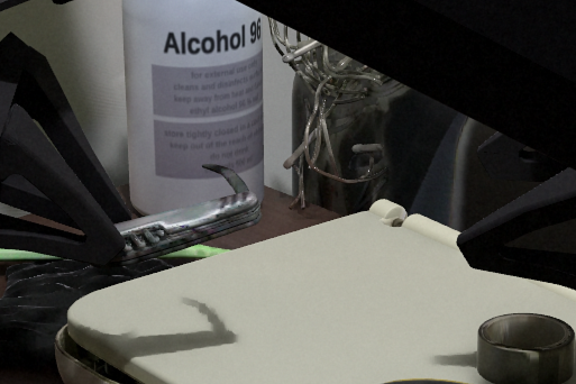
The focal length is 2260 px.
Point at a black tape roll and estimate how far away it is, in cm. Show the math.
Location: (546, 345)
Edge pixels: (477, 351), (574, 351)
Apparent span = 574 - 477 = 97 px
Physical span ~ 3.9 cm
Distance = focal length * physical span / apparent span = 2260 * 3.9 / 97 = 90.9 cm
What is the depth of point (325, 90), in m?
1.177
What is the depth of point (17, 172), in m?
0.852
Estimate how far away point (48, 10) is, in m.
1.312
